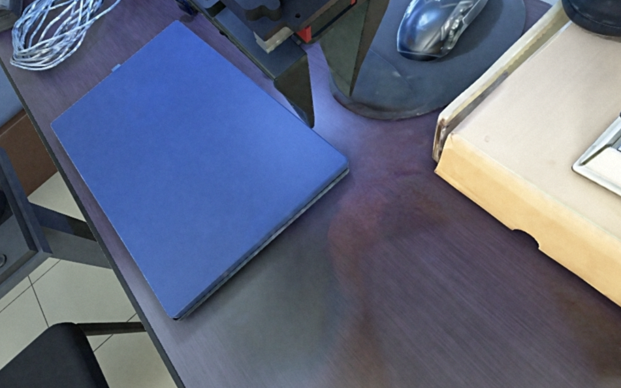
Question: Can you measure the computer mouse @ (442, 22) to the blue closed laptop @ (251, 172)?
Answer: 0.251 m.

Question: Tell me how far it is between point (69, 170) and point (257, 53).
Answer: 0.376 m.

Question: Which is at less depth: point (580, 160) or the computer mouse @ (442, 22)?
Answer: Point (580, 160).

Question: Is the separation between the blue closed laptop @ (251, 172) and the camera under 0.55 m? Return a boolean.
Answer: True

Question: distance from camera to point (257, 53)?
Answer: 0.148 m.

